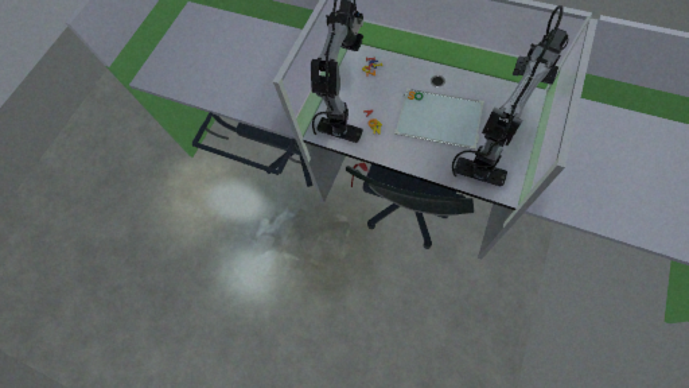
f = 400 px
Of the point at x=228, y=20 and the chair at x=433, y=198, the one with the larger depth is the point at x=228, y=20.
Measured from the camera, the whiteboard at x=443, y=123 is 1.74 m away.
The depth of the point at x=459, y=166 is 1.63 m.
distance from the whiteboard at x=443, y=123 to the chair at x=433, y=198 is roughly 0.39 m
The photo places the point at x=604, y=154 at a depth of 1.62 m.
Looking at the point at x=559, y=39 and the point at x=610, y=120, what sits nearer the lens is the point at x=559, y=39.
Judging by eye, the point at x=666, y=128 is 1.64 m from the camera.
